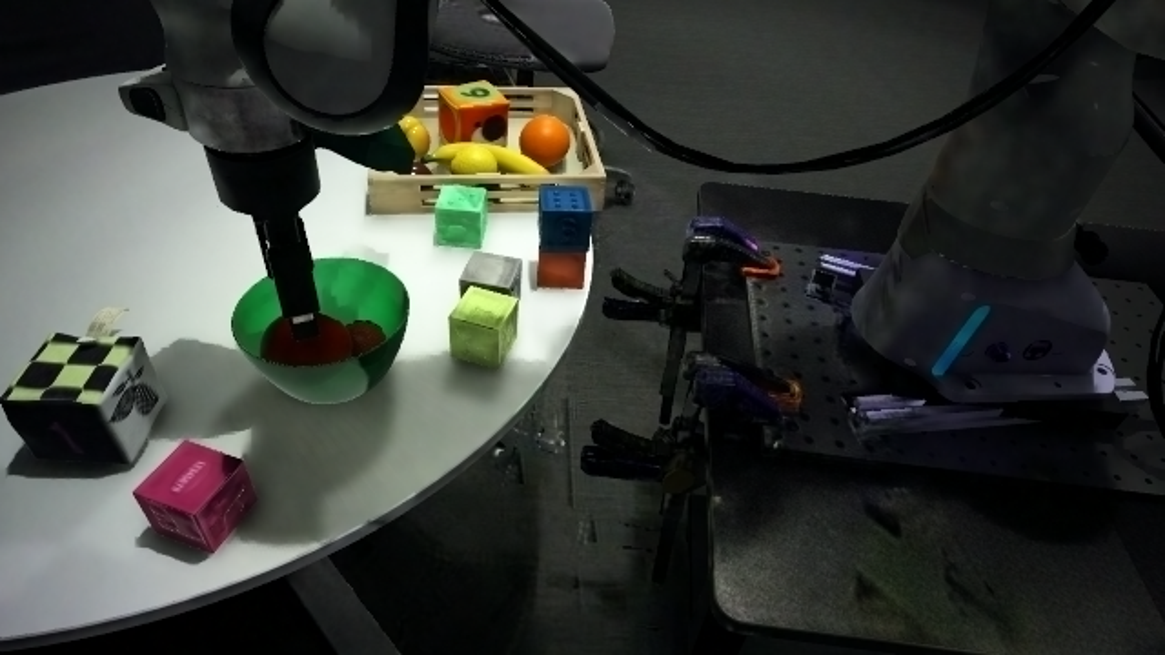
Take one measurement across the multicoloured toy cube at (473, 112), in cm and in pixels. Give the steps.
True span ≈ 10.1 cm
Edge pixels: (438, 111), (507, 114)
Apparent span = √((507 - 438)² + (114 - 111)²) = 69 px
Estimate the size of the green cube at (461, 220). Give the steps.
True span ≈ 7.6 cm
Edge pixels: (461, 185), (461, 246)
Apparent span = 246 - 185 = 61 px
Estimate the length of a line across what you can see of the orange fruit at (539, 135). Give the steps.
True span ≈ 6.8 cm
Edge pixels: (524, 126), (565, 152)
Apparent span = √((565 - 524)² + (152 - 126)²) = 49 px
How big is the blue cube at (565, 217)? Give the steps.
True span ≈ 7.5 cm
Edge pixels: (565, 185), (565, 252)
Apparent span = 252 - 185 = 67 px
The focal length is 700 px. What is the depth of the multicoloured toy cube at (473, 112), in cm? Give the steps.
Distance from the camera = focal length × true span / apparent span = 700 × 10.1 / 69 = 102.5 cm
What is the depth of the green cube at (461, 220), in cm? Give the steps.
Distance from the camera = focal length × true span / apparent span = 700 × 7.6 / 61 = 87.2 cm
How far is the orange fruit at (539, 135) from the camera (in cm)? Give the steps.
Distance from the camera = focal length × true span / apparent span = 700 × 6.8 / 49 = 97.1 cm
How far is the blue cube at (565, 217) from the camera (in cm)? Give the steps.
Distance from the camera = focal length × true span / apparent span = 700 × 7.5 / 67 = 78.4 cm
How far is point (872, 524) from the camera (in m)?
0.547
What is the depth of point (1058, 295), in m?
0.558
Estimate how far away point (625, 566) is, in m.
1.368
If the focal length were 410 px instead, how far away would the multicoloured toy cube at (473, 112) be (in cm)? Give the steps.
Distance from the camera = focal length × true span / apparent span = 410 × 10.1 / 69 = 60.0 cm
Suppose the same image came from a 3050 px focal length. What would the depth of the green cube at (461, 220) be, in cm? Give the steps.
Distance from the camera = focal length × true span / apparent span = 3050 × 7.6 / 61 = 380.0 cm
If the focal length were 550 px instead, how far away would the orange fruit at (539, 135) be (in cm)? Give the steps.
Distance from the camera = focal length × true span / apparent span = 550 × 6.8 / 49 = 76.3 cm
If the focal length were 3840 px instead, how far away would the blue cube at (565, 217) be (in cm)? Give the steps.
Distance from the camera = focal length × true span / apparent span = 3840 × 7.5 / 67 = 429.9 cm
